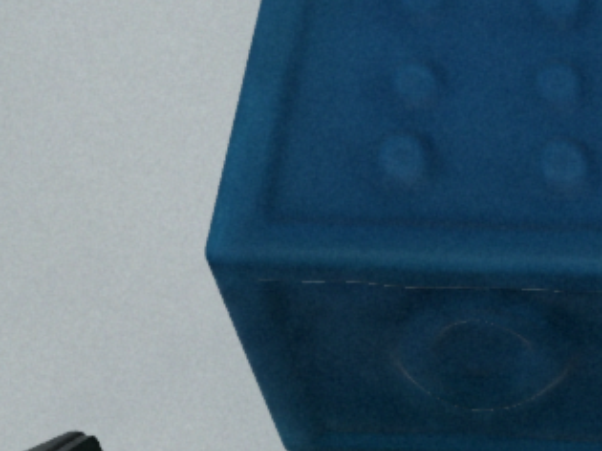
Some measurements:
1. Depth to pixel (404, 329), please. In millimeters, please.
137 mm
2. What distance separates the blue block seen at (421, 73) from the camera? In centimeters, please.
13.7 cm
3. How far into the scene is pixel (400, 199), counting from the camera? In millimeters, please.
129 mm
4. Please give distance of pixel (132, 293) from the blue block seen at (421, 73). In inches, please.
10.1 in
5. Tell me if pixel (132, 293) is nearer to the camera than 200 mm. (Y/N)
N
